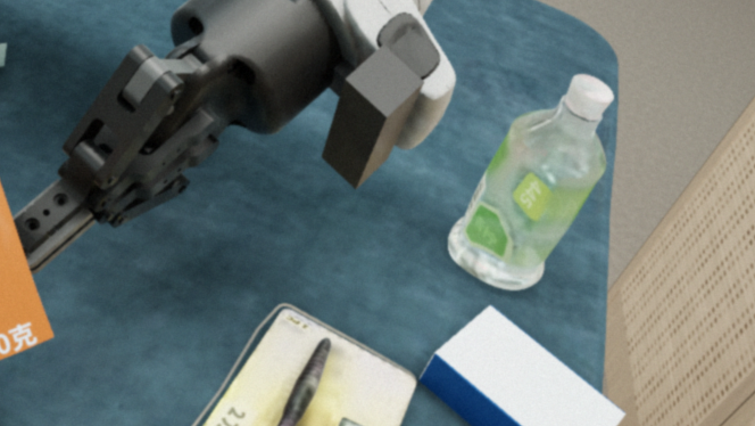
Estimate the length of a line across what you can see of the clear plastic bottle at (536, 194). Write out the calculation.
True size: about 6.4 cm
Opposite edges: (488, 166), (575, 217)
Size in pixels = sqrt((575 - 488)^2 + (217 - 166)^2) = 101 px
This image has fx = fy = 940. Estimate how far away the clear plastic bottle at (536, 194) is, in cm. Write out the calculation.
Distance from the camera = focal length * true size / size in pixels = 940 * 6.4 / 101 = 59.6 cm
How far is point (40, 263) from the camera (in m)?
0.41
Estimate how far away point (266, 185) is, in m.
0.64
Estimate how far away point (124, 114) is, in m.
0.39
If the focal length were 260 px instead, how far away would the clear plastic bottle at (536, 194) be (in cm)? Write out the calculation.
Distance from the camera = focal length * true size / size in pixels = 260 * 6.4 / 101 = 16.5 cm
